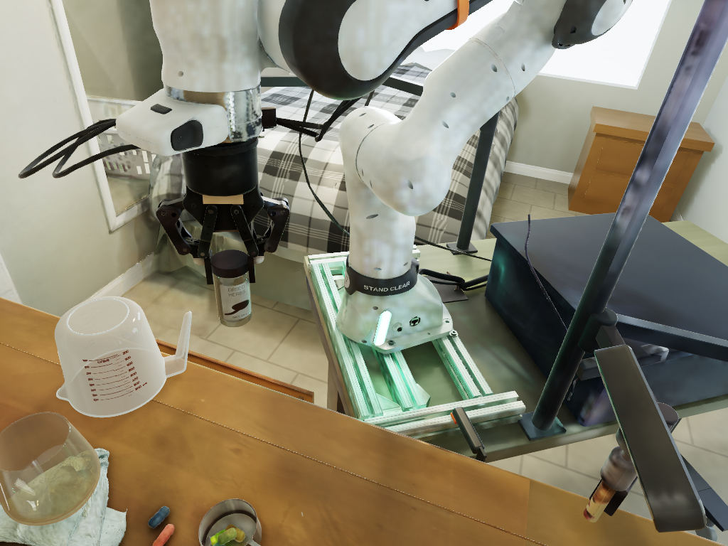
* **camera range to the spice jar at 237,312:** 22.6 inches
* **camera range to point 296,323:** 83.1 inches
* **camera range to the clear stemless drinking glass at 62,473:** 18.6 inches
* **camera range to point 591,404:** 30.1 inches
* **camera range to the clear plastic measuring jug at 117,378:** 24.3 inches
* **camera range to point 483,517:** 22.2 inches
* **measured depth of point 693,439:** 69.0 inches
